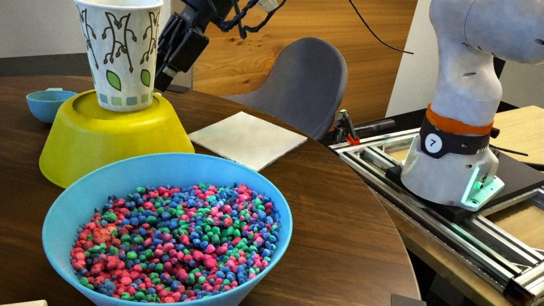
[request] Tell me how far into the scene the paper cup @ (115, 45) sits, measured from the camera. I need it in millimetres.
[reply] About 409 millimeters.
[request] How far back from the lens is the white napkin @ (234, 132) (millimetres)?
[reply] The white napkin @ (234, 132) sits about 572 millimeters away.
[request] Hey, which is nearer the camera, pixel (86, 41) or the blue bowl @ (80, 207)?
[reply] Should be the blue bowl @ (80, 207).
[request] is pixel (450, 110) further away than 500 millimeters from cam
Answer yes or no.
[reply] Yes
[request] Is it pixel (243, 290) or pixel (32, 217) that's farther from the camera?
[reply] It would be pixel (32, 217).
